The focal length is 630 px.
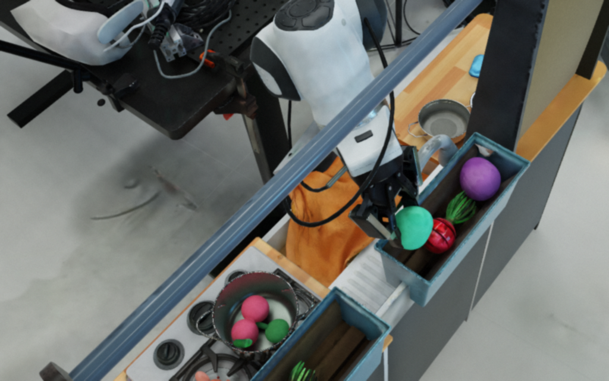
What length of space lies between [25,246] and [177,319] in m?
1.047

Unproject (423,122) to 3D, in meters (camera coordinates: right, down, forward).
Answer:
(0.232, -0.132, 1.224)

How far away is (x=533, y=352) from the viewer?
152.4 centimetres

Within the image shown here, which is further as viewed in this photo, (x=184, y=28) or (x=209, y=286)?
(x=184, y=28)

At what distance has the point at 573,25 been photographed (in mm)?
1023

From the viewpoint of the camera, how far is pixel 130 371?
989 mm

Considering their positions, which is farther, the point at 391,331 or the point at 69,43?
the point at 69,43

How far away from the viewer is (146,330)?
49.7 cm

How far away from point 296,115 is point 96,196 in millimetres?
678

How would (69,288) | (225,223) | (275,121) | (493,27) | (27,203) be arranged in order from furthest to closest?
(27,203)
(69,288)
(275,121)
(493,27)
(225,223)

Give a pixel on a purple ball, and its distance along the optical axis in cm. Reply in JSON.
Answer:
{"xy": [476, 184], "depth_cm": 94.2}

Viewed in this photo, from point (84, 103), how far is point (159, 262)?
73.7cm

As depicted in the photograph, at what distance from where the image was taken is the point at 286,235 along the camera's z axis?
1.180m

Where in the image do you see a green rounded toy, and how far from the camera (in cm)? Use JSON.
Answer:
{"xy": [416, 221], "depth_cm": 84.5}

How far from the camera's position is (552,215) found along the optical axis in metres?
1.730

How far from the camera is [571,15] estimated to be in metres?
0.988

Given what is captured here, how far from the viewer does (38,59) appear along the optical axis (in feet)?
3.322

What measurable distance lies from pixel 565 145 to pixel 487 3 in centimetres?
94.2

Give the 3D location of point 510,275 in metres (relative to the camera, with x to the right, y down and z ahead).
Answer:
(0.539, 0.222, 1.643)
